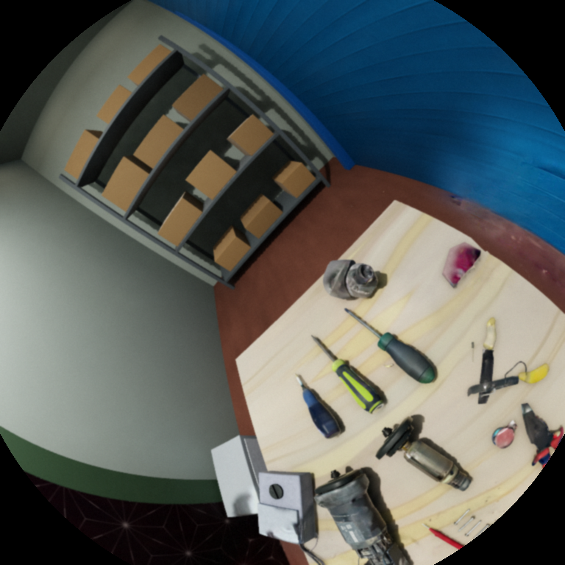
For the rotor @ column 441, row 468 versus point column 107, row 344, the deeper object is point column 107, row 344.
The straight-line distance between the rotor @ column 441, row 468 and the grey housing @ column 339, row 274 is 0.37 metres.
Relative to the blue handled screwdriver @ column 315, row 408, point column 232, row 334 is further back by 1.27 metres.
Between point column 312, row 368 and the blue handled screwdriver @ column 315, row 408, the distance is 0.10 metres.
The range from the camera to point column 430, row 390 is 0.26 metres.
